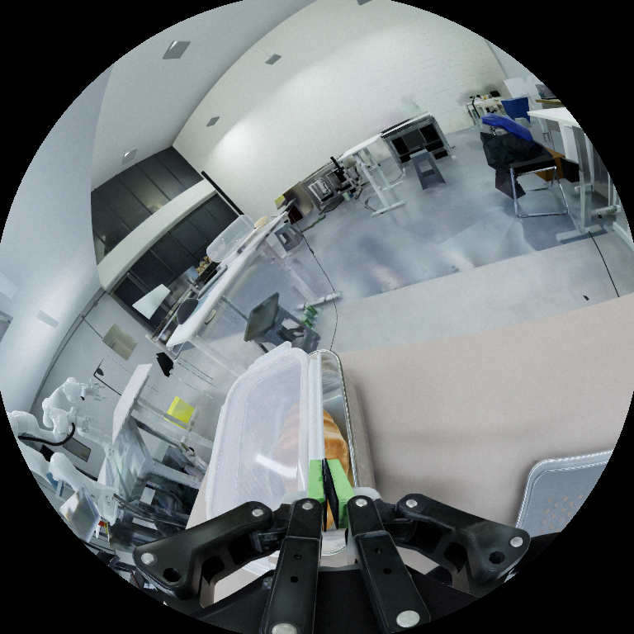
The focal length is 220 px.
Please verify whether the lens is less than 50 cm from point <338, 400>. True or false?
true
How far from the camera would you say point <364, 277> is? (Unit: cm) Just the number.
192.6
What's the camera depth reading for point <272, 537>? (Unit: cm) Just the number.
5.6
